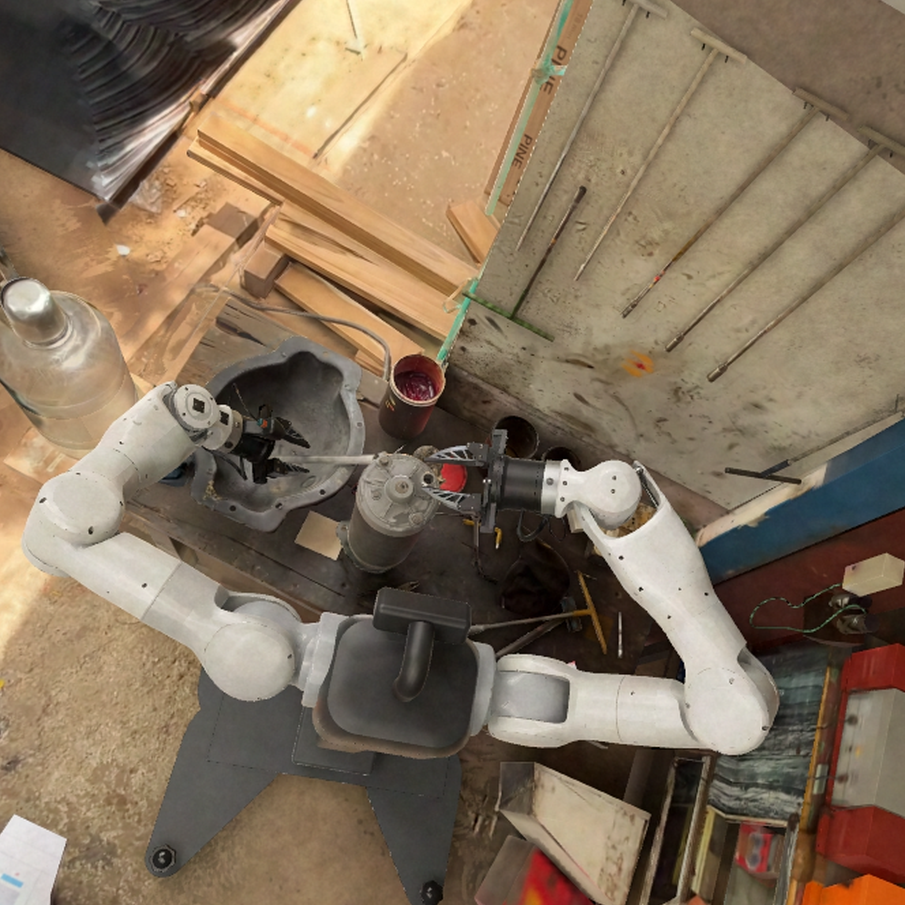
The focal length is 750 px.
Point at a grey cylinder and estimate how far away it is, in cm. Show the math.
Position in the image: (391, 492)
Opposite edges: (357, 488), (427, 523)
Span in the image = √((427 − 357)² + (523 − 488)²) = 78 px
True span ≈ 12.7 cm
Distance = focal length × true span / span in the image = 750 × 12.7 / 78 = 122.1 cm
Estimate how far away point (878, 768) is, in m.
1.45
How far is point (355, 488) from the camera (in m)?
1.58
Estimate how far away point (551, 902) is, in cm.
193.4
